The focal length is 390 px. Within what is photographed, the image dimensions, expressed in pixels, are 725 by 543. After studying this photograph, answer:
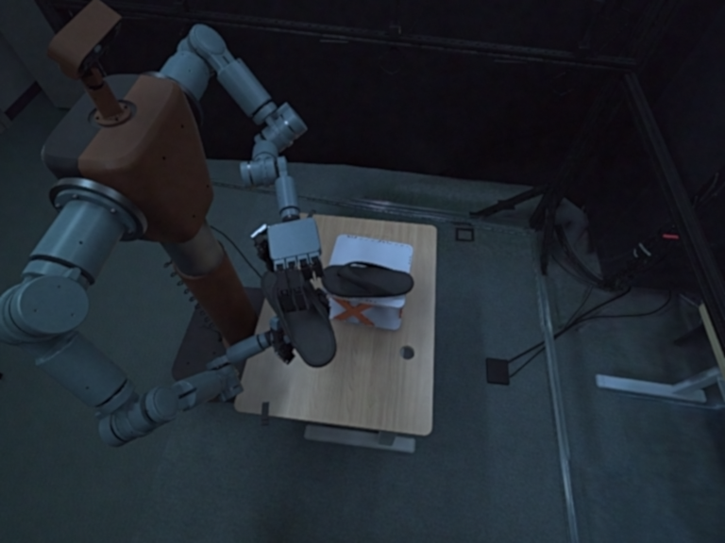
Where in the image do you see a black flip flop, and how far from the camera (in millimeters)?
[371,283], 1170 millimeters

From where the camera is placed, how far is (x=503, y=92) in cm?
202.5

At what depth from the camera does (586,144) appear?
180.0cm

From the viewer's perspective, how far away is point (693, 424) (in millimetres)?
1736

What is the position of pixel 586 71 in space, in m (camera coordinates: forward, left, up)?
(1.895, -1.083, 0.969)

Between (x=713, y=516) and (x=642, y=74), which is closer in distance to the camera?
(x=713, y=516)

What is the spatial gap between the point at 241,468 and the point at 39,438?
902 millimetres

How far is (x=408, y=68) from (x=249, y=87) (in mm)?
1238

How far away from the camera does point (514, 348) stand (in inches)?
75.97

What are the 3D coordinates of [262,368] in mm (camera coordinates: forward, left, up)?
(1262, 320, -311)

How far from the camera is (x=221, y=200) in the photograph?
2463 mm

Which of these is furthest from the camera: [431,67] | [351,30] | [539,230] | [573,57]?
[539,230]

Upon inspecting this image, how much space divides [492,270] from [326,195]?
1.083 metres

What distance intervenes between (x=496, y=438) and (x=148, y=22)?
100.88 inches

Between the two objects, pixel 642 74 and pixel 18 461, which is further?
pixel 642 74

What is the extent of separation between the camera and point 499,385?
183.0cm

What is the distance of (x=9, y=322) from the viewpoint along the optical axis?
1.970 ft

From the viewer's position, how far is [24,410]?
1763 millimetres
